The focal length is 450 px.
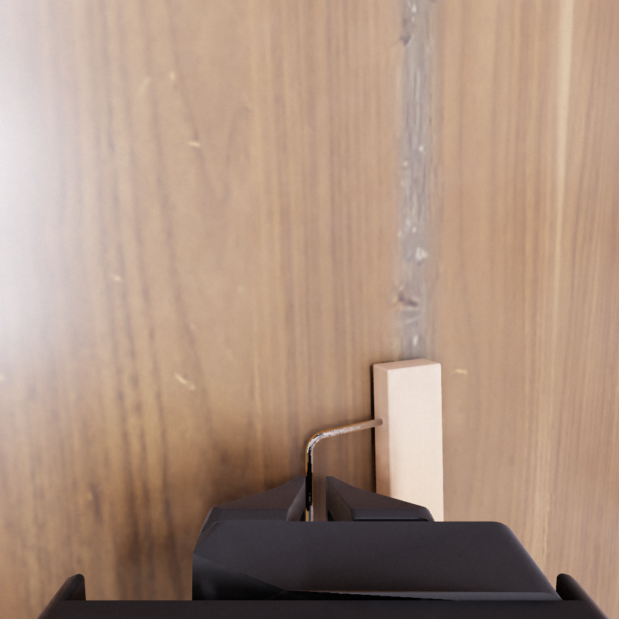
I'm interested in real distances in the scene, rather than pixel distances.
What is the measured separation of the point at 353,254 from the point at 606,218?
173 millimetres

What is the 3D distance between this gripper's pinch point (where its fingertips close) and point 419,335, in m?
0.083

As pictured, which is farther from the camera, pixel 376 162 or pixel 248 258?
pixel 376 162

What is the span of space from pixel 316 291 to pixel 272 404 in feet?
0.157

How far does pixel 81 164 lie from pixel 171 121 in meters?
0.032

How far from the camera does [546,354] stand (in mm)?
252

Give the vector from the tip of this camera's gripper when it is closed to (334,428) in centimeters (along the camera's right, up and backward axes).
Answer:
(0.8, 2.5, -0.1)

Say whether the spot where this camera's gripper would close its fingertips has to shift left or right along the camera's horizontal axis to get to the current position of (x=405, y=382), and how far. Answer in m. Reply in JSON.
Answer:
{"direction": "right", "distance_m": 0.037}

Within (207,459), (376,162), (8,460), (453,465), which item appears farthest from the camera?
(453,465)

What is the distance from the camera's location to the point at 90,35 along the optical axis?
0.458 ft

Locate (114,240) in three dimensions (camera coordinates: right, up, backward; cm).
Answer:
(-6.4, 2.2, -14.8)

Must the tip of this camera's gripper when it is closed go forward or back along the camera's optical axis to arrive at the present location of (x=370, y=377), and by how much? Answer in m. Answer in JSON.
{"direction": "forward", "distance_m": 0.020}

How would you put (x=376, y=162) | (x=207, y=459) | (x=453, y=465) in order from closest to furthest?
(x=207, y=459)
(x=376, y=162)
(x=453, y=465)

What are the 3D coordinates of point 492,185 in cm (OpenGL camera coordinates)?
(8.9, 6.0, -22.1)

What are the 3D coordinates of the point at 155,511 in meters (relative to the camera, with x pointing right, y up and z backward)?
(-0.055, -0.072, -0.163)

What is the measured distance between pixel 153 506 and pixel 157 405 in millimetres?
37

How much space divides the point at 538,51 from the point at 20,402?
0.271 metres

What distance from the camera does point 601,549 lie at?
0.969 ft

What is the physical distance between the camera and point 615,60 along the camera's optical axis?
0.833 feet

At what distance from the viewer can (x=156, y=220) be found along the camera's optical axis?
0.153 metres

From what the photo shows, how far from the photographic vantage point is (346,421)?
196mm

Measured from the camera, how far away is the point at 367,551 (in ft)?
0.311

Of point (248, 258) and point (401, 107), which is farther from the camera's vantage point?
point (401, 107)

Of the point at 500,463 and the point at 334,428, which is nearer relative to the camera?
the point at 334,428

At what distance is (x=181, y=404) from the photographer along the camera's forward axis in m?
0.163

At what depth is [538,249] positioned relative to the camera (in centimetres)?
24.1

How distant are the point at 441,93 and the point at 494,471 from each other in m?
0.190
